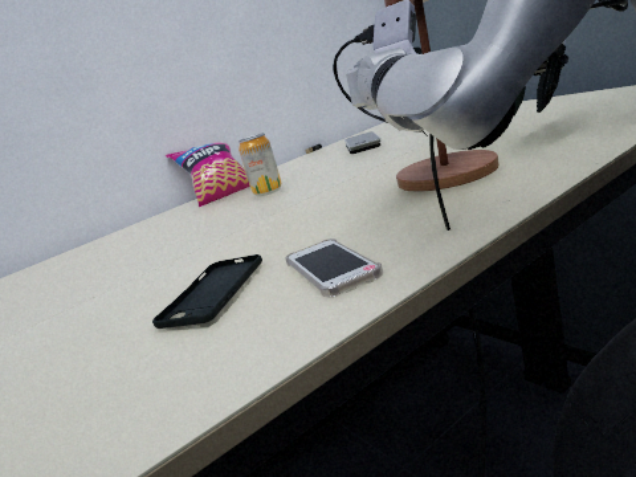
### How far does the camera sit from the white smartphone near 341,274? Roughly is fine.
That's 0.47 m.

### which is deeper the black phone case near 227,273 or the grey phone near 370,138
That would be the grey phone.

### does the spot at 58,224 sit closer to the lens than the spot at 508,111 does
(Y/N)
N

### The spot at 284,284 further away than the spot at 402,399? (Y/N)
N

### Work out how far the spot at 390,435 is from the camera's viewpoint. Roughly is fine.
Looks like 1.34 m.

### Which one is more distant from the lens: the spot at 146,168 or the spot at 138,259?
That's the spot at 146,168.

